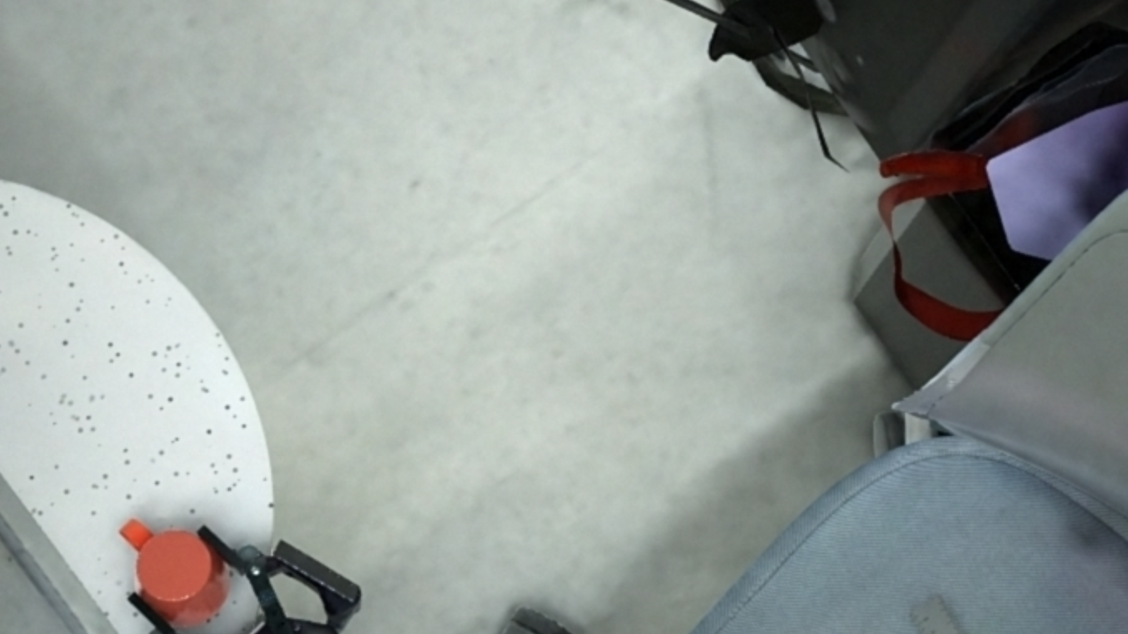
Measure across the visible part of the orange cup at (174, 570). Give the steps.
Real size ≈ 7.7 cm
Endpoints: (126, 522), (216, 612)
Apparent size = √((216 - 126)² + (612 - 522)²) = 127 px
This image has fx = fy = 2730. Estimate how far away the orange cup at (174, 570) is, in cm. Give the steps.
Distance = focal length · real size / apparent size = 2730 · 7.7 / 127 = 165.5 cm
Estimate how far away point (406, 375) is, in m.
2.312
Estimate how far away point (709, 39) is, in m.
2.389
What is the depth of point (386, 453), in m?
2.302
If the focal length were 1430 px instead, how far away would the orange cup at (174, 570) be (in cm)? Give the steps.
Distance = focal length · real size / apparent size = 1430 · 7.7 / 127 = 86.7 cm
